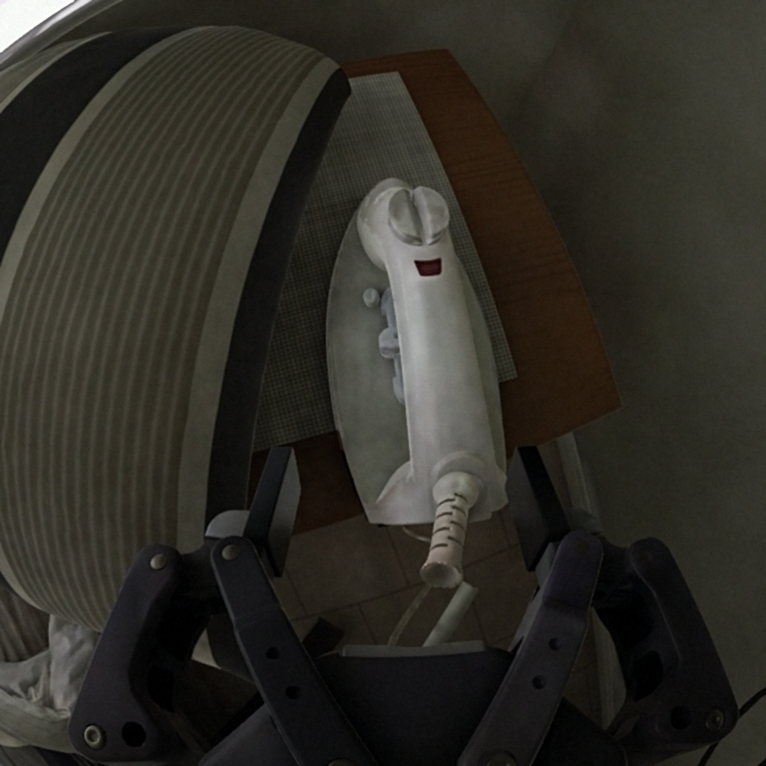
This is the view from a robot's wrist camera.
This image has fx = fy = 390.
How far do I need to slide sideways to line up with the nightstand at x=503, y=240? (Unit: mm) Right by 94 mm
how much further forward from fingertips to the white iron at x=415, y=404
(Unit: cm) Approximately 2.8 cm
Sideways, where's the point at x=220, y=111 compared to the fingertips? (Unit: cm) Left by 8.9 cm
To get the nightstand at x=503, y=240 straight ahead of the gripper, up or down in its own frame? Up
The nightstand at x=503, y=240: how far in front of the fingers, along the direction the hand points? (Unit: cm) Approximately 21.6 cm
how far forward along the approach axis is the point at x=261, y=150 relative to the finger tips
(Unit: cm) Approximately 10.2 cm
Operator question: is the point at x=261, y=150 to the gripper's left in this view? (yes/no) Yes
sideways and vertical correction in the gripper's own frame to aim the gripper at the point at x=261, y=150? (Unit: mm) Left by 69 mm, up by 105 mm
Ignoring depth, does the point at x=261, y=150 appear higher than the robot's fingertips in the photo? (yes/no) Yes
